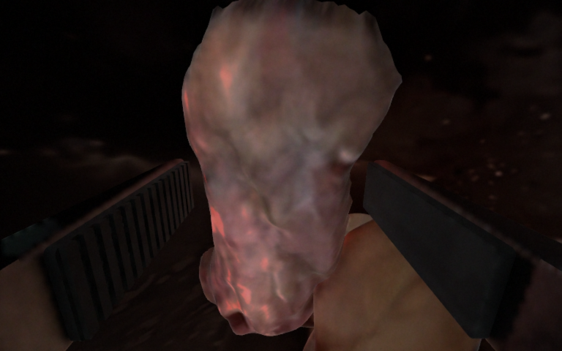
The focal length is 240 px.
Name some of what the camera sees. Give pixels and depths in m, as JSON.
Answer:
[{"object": "pink raw meat", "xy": [309, 109], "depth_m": 0.081}]

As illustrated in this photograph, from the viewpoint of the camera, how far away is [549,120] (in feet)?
0.314

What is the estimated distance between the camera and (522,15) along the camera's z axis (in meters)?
0.078

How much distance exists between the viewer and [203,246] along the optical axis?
19.2 centimetres

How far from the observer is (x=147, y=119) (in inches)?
5.35

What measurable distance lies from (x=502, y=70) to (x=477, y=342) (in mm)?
121

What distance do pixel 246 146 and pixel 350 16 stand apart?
5.8cm

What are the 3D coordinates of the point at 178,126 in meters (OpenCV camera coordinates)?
(-0.060, -0.029, 0.143)

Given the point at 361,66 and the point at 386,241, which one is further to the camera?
the point at 386,241

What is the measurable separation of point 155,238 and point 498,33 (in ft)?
0.432

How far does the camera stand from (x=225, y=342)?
0.647ft

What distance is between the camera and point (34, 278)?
0.127 feet

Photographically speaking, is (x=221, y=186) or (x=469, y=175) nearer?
(x=221, y=186)

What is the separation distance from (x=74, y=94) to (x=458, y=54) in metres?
0.169

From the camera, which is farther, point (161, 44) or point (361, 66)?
point (161, 44)

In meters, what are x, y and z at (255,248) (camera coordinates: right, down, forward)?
(-0.012, 0.035, 0.116)

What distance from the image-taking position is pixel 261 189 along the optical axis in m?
0.093

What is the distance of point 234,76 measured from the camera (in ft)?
0.274
